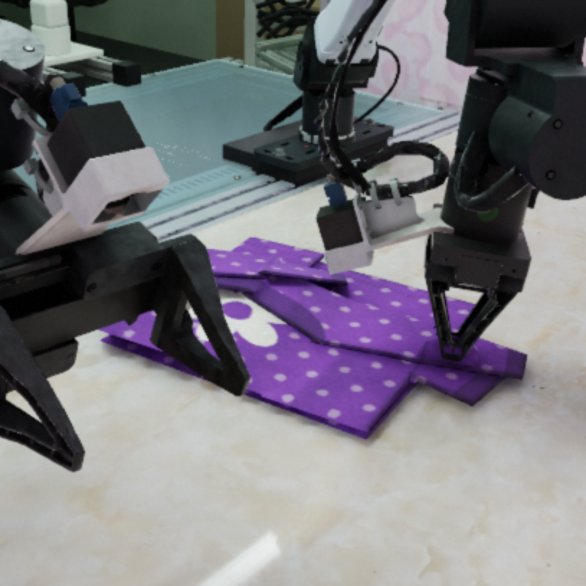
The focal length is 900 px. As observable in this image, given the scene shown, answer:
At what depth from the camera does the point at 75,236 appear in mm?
437

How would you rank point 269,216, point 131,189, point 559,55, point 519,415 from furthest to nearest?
point 269,216 > point 519,415 > point 559,55 > point 131,189

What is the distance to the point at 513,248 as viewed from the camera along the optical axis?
61.3 centimetres

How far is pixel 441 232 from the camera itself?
2.049 ft

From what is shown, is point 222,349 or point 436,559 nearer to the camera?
point 222,349

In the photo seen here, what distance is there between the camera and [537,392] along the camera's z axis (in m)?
0.669

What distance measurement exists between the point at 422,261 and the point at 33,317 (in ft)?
1.665

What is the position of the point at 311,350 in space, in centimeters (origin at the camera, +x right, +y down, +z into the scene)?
(1.4, 4.4, 69.1)

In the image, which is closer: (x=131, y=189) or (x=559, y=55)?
(x=131, y=189)

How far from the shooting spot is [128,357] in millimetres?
694

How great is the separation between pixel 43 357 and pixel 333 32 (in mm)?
615

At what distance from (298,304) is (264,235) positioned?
7.37 inches

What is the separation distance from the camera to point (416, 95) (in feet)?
4.546

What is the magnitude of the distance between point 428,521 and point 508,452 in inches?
3.69

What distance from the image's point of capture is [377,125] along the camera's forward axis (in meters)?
1.161

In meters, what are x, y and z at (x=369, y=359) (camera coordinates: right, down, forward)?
(0.058, 0.050, 0.685)

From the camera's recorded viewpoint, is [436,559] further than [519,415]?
No

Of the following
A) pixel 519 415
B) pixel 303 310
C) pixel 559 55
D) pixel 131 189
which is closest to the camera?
pixel 131 189

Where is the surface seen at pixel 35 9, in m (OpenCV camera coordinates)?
(-0.404, -0.444, 1.395)

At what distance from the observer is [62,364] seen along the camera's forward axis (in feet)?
1.512

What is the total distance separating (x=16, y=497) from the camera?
1.789ft

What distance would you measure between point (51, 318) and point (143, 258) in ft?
0.178

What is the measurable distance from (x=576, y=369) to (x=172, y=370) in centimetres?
31.0
